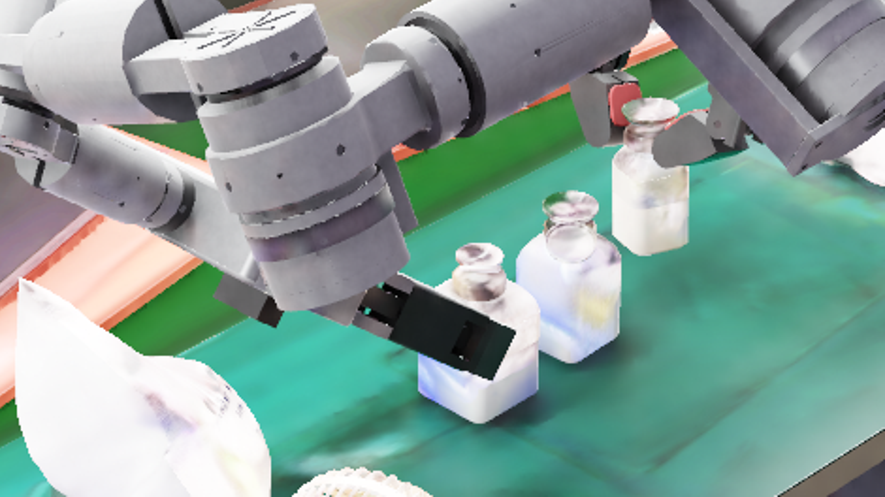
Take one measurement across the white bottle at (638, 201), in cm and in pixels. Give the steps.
Physical span: about 5.5 cm
Edges: (612, 201), (687, 201)
Span in pixels = 687 - 612 = 75 px
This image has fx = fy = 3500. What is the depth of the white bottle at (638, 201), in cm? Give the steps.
Distance = focal length * physical span / span in pixels = 3500 * 5.5 / 75 = 256.7 cm
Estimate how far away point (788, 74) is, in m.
1.887
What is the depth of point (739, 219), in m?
2.647
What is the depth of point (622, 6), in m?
1.870
